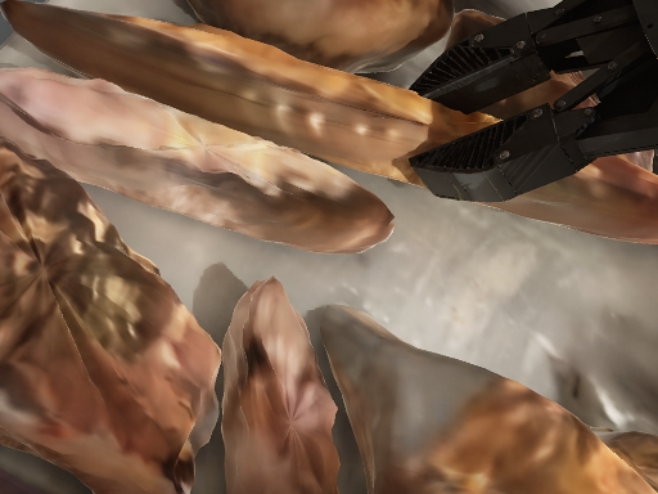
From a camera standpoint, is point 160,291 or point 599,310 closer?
point 160,291

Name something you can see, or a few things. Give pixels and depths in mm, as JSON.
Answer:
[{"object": "cut rib", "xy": [319, 205], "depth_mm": 467}]

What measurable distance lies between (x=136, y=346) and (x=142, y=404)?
2.3cm

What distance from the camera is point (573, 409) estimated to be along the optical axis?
51.4 cm

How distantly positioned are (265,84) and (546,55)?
138 mm

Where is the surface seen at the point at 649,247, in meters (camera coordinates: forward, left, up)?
(0.624, -0.185, 0.000)

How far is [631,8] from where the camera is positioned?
0.484 meters

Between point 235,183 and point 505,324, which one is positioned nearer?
point 235,183

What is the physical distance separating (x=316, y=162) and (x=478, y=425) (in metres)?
0.150

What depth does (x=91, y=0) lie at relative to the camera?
0.509 metres

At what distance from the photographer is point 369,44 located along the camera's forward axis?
1.763 ft

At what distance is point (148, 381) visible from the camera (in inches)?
14.72

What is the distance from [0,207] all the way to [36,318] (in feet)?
0.151

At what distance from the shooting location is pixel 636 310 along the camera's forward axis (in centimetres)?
58.3

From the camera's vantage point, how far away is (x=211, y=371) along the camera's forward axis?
399 mm

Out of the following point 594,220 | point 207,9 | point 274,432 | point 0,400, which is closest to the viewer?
point 0,400

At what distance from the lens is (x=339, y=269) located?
0.490 meters

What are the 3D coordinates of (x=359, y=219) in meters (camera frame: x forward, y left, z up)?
(0.480, -0.013, 0.012)
